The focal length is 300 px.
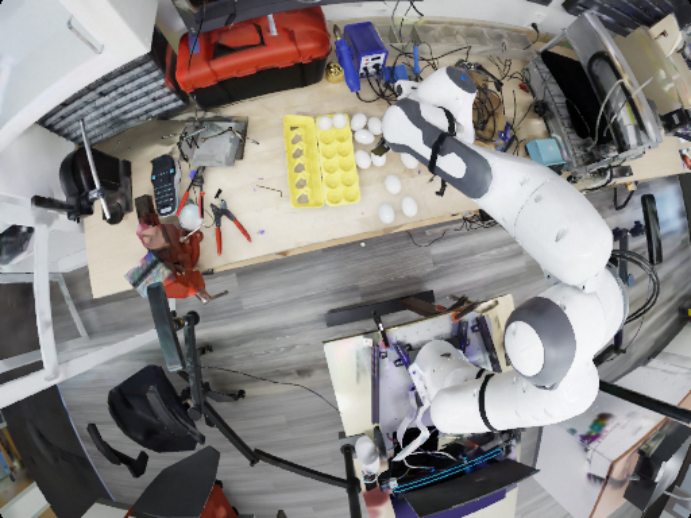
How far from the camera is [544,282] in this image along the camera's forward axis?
1891mm

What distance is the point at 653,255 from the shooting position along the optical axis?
0.42 metres

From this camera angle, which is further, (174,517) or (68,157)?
(174,517)

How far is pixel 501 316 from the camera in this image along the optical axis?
0.92 m

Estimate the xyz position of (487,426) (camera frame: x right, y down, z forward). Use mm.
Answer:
(258, 304, 433)

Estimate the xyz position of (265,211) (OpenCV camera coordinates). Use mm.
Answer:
(-241, -144, 858)

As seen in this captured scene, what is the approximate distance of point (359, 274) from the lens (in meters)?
1.81

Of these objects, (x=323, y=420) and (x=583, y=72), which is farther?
(x=323, y=420)

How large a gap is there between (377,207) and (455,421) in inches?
24.59

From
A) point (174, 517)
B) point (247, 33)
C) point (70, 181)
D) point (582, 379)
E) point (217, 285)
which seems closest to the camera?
point (582, 379)

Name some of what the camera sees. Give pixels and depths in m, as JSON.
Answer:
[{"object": "yellow egg carton", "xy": [340, 189], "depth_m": 0.841}, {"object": "blue soldering station", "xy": [370, 47], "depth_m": 0.748}]

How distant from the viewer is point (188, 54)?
2.094ft

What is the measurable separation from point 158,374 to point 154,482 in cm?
60.1

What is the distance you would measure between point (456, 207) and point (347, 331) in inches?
44.94

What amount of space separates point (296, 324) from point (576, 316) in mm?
1659

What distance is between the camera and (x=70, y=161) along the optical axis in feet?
1.73

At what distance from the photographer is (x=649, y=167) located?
0.99m

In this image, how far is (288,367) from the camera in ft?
5.79
